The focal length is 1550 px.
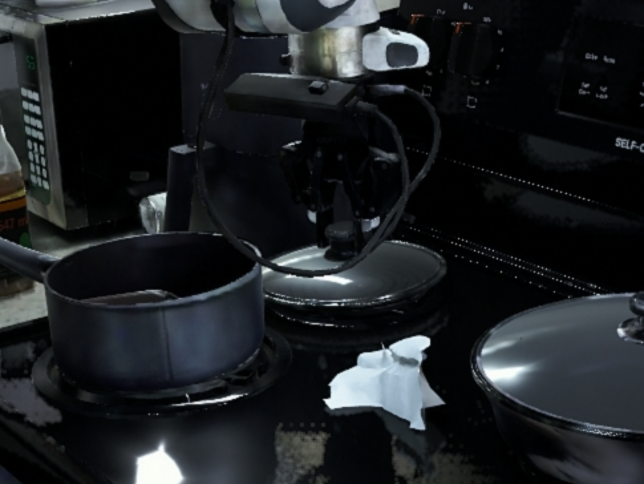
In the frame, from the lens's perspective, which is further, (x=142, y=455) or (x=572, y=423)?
(x=142, y=455)

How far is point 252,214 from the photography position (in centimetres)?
170.2

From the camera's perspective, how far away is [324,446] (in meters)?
1.219

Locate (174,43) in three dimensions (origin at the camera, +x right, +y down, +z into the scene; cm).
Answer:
(-18.4, -24.8, 192.9)

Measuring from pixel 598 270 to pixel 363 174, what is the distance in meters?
0.243

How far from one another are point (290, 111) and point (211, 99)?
0.330 ft

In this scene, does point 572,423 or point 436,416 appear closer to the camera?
point 572,423

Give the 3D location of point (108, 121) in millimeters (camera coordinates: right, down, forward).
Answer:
(-263, -148, 1903)

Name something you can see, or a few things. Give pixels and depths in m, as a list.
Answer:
- black frying pan (594,472): 1.069 m
- white tissue (391,375): 1.277 m
- saucepan (174,357): 1.289 m

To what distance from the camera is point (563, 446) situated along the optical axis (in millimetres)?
1071

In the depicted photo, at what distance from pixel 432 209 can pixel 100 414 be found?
0.534 meters

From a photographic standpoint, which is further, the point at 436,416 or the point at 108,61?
the point at 108,61

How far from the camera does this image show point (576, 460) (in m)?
1.072

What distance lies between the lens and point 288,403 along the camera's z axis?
130.1 centimetres

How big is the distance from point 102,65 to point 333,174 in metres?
0.493

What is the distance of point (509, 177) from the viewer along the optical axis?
5.173ft

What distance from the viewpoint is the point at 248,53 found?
5.424 feet

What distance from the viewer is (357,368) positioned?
4.404 feet
